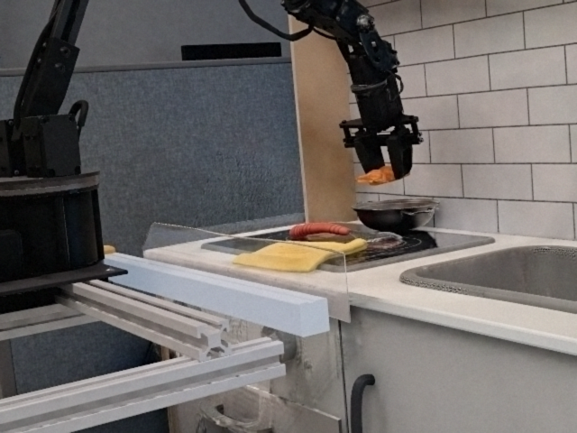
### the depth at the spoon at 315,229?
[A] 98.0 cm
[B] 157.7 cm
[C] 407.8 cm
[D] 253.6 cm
[A]

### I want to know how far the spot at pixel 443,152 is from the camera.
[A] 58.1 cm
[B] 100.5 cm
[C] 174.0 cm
[B]

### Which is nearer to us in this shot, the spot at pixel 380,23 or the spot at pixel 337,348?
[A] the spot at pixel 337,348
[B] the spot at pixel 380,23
[A]

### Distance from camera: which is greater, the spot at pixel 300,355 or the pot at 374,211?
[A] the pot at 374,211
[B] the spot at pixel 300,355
[A]

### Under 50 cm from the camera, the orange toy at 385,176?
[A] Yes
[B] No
[B]

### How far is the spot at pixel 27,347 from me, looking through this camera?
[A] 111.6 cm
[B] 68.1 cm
[A]

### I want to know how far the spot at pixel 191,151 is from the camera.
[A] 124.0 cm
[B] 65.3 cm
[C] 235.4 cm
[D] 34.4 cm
[A]

